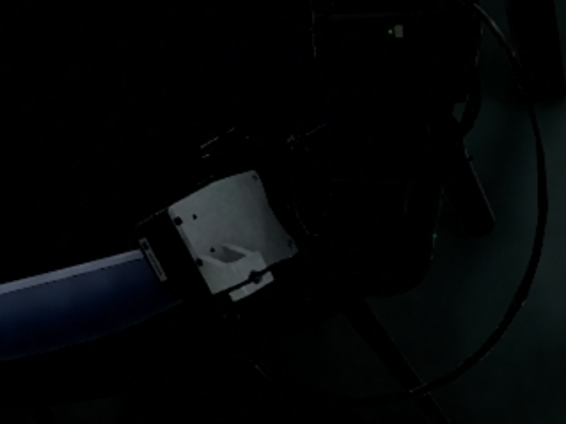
Operator: Which of these is closer to the viewer: pixel 233,117 or pixel 316,181?
Options: pixel 233,117 | pixel 316,181
Robot: pixel 316,181
Operator: Which of these is closer to the viewer: pixel 267,263 or pixel 39,61?
Options: pixel 39,61 | pixel 267,263
Robot: pixel 267,263
Operator: Which of these is closer to the viewer: pixel 279,64 or pixel 231,290?
Options: pixel 231,290 | pixel 279,64
Robot: pixel 231,290
Operator: Find the distance between pixel 98,357 and the camera.
Options: 8.3 ft | 5.7 ft | 4.0 ft | 2.7 ft
Robot: 4.0 ft
Operator: What's the distance between pixel 267,263 and pixel 98,357?
Options: 0.6 ft | 1.8 ft | 3.1 ft | 1.0 ft
Robot: 1.0 ft
Operator: How far is pixel 316,181 to pixel 39,61?
Options: 1.9 ft | 2.8 ft
Robot: 1.9 ft
Operator: How far is pixel 233,117 from pixel 231,290?
Options: 1.6 ft | 2.4 ft
Robot: 1.6 ft
